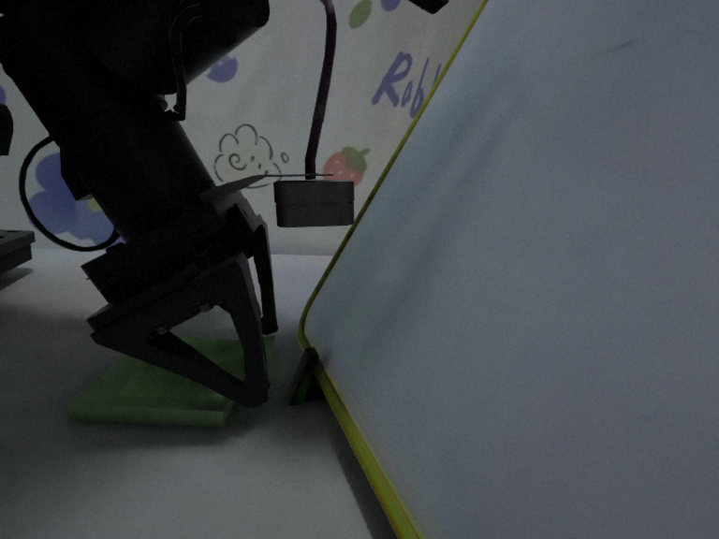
From the viewpoint, the spot at (111, 358) is farther than the spot at (338, 400) by approximately 61 millimetres.
From the viewpoint, the spot at (10, 384) is farther than the spot at (98, 70) by approximately 45 millimetres.
From the viewpoint, the spot at (164, 441) is farther than the spot at (702, 307) by approximately 96 millimetres.
From the viewpoint, the black whiteboard stand at (300, 385) is farther than the spot at (693, 332) by approximately 132 millimetres.
A straight line from the spot at (693, 332) to the black whiteboard stand at (300, 385) would be 180 millimetres long.
The actual distance between the spot at (338, 400) and the spot at (164, 441) is close to 86 millimetres.
